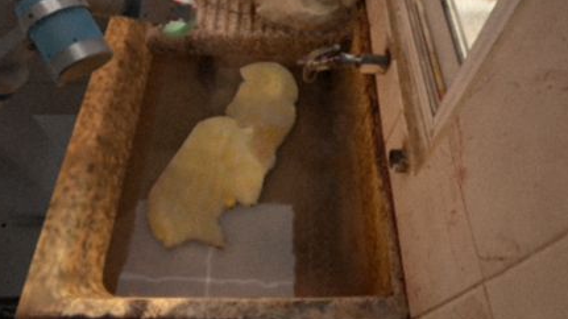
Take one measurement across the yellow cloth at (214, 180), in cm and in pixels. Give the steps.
Physical size ≈ 26.1 cm
Opposite edges: (166, 248), (250, 130)
Size in pixels = √((250 − 166)² + (248 − 130)²) = 145 px
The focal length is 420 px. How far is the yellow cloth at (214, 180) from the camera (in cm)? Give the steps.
Depth = focal length × physical size ÷ size in pixels = 420 × 26.1 ÷ 145 = 75.6 cm
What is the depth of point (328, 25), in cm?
86.9
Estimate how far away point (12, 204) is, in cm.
108.4
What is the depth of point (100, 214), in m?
0.67
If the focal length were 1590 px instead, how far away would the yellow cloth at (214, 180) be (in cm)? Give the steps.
Depth = focal length × physical size ÷ size in pixels = 1590 × 26.1 ÷ 145 = 286.2 cm
